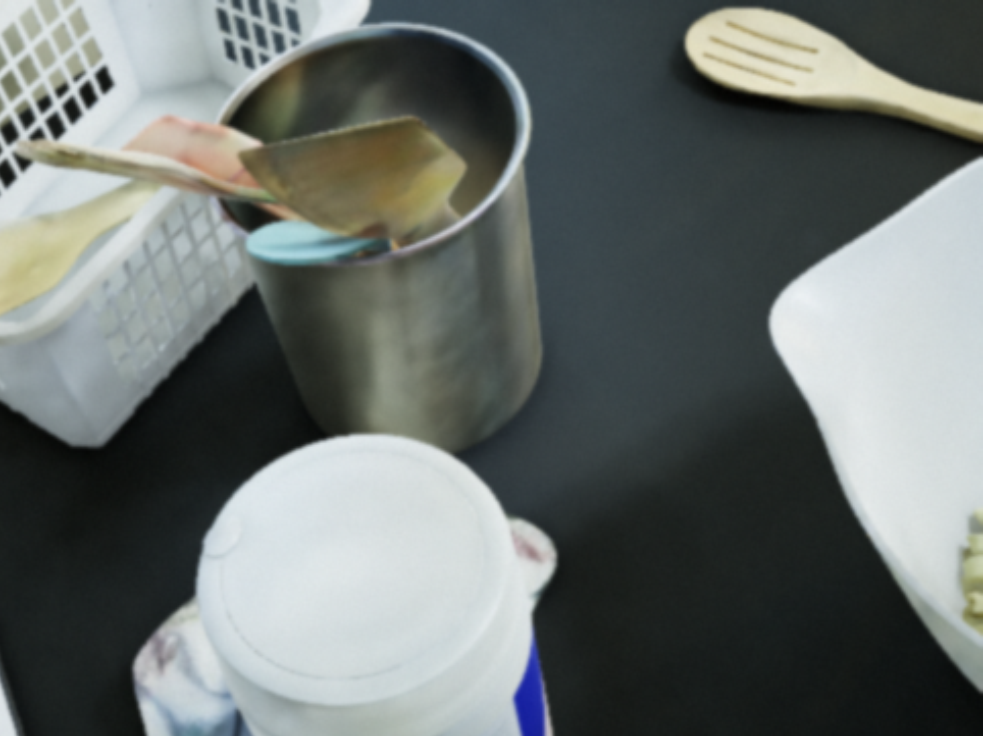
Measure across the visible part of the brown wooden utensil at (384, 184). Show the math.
Actual size ≈ 6.9 cm
Opposite edges: (283, 204), (466, 168)
Size in pixels = √((466 − 283)² + (204 − 168)²) = 187 px
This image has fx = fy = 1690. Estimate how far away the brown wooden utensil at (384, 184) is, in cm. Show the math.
Distance = focal length × actual size / size in pixels = 1690 × 6.9 / 187 = 62.4 cm
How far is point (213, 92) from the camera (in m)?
1.002
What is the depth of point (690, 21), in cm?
96.3
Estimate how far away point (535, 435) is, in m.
0.822
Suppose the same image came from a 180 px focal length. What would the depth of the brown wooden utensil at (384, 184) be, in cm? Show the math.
Distance = focal length × actual size / size in pixels = 180 × 6.9 / 187 = 6.6 cm
